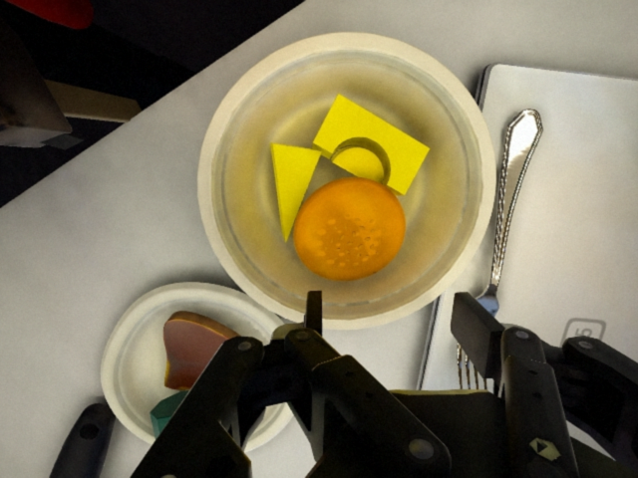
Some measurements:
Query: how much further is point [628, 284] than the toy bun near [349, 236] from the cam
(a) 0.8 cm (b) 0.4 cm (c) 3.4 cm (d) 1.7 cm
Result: (c) 3.4 cm
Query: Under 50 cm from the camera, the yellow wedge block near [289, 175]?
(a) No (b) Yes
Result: (b) Yes
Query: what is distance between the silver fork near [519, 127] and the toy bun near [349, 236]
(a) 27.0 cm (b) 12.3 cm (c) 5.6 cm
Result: (b) 12.3 cm
